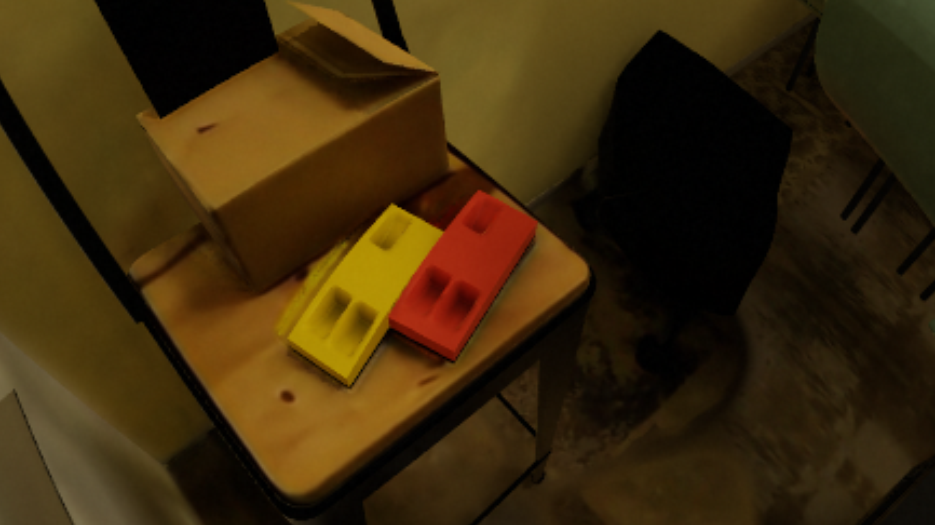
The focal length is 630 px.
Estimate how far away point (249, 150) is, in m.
0.448
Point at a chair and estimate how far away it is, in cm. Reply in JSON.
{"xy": [292, 439], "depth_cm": 44.4}
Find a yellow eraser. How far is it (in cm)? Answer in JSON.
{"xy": [333, 314], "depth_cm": 47.6}
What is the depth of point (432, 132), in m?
0.509
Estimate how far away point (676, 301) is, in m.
1.312
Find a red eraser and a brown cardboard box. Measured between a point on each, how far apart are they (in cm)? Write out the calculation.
Red eraser: pixel (465, 256), depth ≈ 47.1 cm
Brown cardboard box: pixel (331, 85), depth ≈ 47.6 cm
Gap across the image ≈ 17.8 cm
Depth gap = 47.6 - 47.1 = 0.5 cm
Total distance = √(gap across the image² + depth gap²) = √(17.8² + 0.5²) = 17.8 cm
